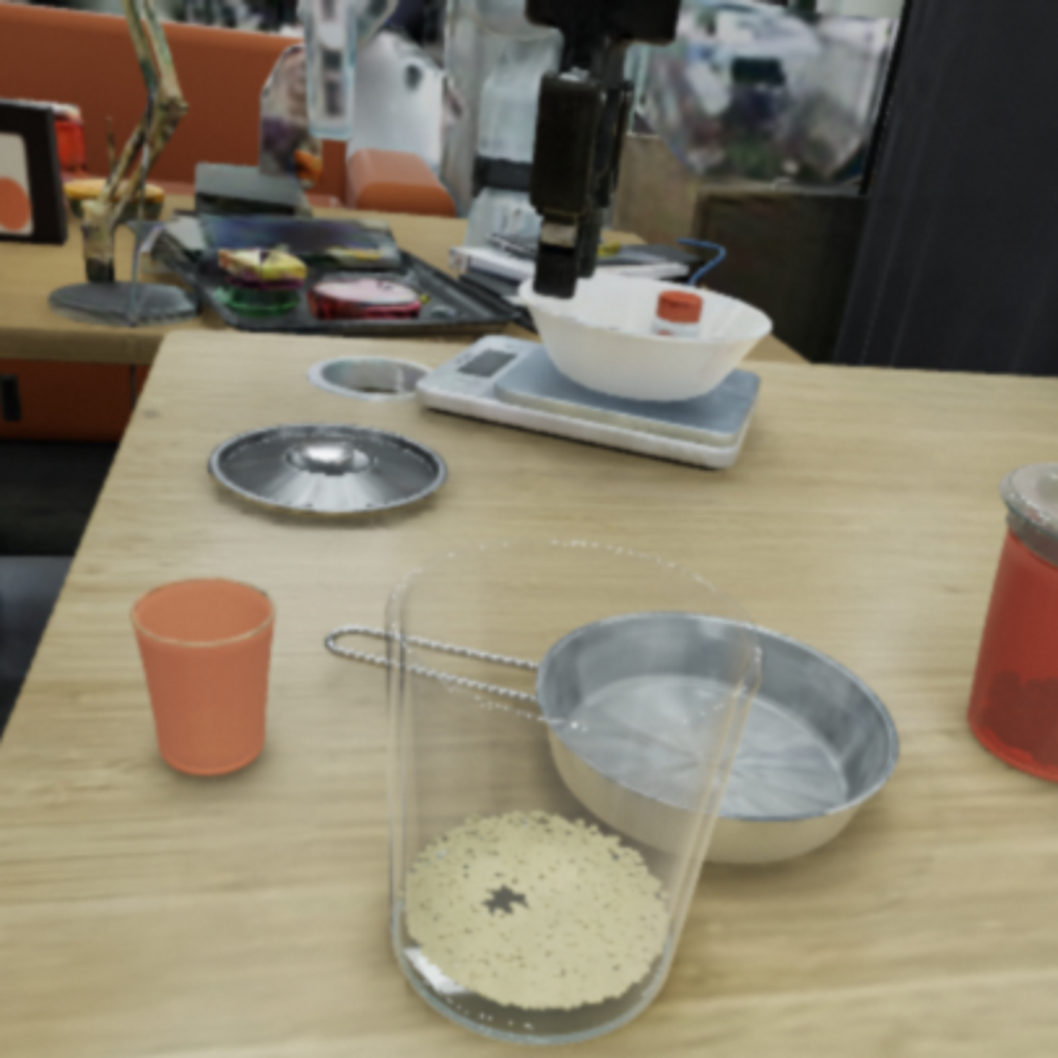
the kitchen scale camera range = 61cm
the round silver metal lid at (308, 482) camera range = 51cm
the large red cup at (1043, 635) camera range = 35cm
the clear cup at (586, 877) camera range = 22cm
the small orange cup at (180, 630) camera range = 34cm
the clear cup at (586, 877) real width = 8cm
the small orange cup at (180, 630)_width = 4cm
estimated 3D distance, the round silver metal lid at (308, 482) to the clear cup at (586, 877) = 34cm
